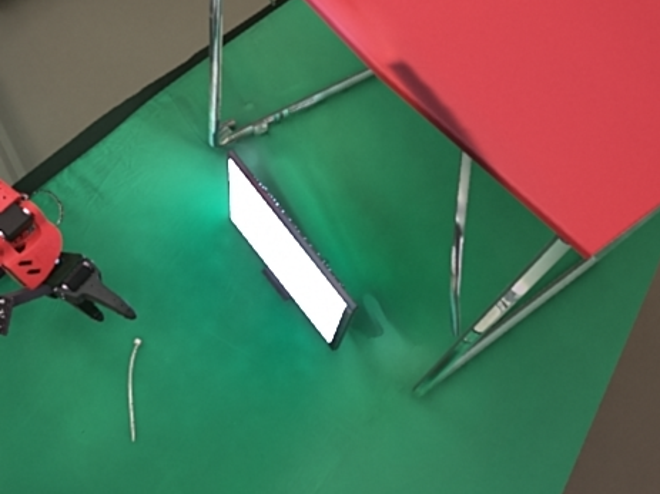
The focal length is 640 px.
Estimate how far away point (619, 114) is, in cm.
54.0
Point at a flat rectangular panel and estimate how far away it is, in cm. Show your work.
Location: (311, 292)
Endpoints: (228, 186), (346, 333)
Size in the image = sqrt((346 - 228)^2 + (333 - 186)^2) = 189 px
Real size: about 24.9 cm
Depth = focal length * real size / size in the image = 640 * 24.9 / 189 = 84.3 cm
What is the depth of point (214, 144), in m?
0.966
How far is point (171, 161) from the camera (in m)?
0.967
